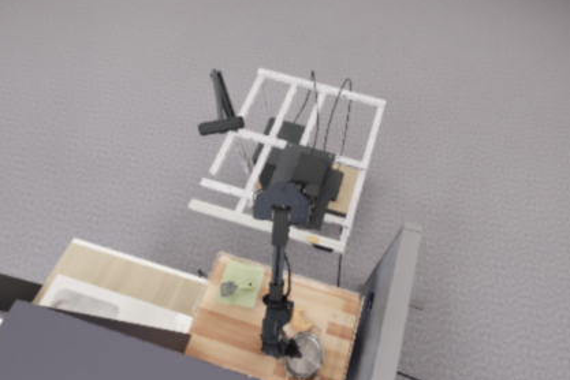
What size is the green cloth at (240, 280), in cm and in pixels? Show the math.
Physical size ~ 10.1 cm
Edges: (234, 304), (246, 264)
Size in the image = sqrt((246 - 234)**2 + (304 - 264)**2) = 42 px
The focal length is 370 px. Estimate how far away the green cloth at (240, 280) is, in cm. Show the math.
Distance = focal length * physical size / size in the image = 370 * 10.1 / 42 = 89.0 cm
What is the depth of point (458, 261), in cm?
161.6
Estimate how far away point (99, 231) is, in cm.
159.2
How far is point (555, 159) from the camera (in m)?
1.889
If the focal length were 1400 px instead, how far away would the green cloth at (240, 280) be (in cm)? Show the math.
Distance = focal length * physical size / size in the image = 1400 * 10.1 / 42 = 336.7 cm
